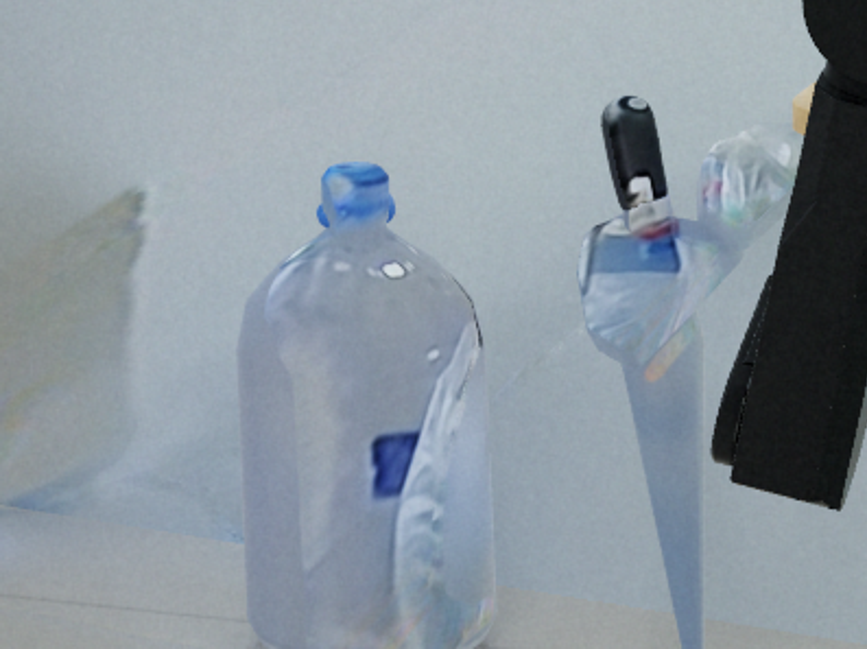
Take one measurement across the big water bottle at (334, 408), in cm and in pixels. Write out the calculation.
Physical size ≈ 26.1 cm
Edge pixels: (238, 412), (486, 402)
Size in the image = √((486 − 238)² + (412 − 402)²) = 248 px
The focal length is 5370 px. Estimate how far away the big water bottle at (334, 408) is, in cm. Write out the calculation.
Distance from the camera = focal length × physical size / size in the image = 5370 × 26.1 / 248 = 565.1 cm
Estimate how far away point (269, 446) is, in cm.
560.6
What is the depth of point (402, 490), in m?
5.579
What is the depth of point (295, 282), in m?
5.593
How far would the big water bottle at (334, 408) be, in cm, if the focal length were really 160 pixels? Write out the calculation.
Distance from the camera = focal length × physical size / size in the image = 160 × 26.1 / 248 = 16.8 cm
